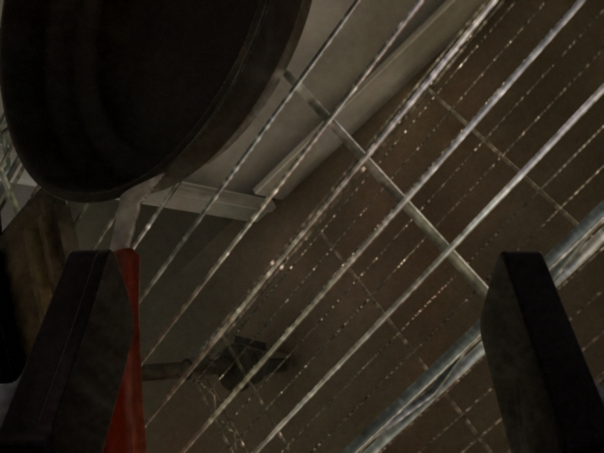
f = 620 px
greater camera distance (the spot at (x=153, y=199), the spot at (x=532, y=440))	spot at (x=153, y=199)
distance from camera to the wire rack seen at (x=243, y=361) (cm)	103.4
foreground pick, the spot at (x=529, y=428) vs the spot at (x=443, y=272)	spot at (x=529, y=428)
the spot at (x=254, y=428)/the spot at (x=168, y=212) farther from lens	spot at (x=168, y=212)
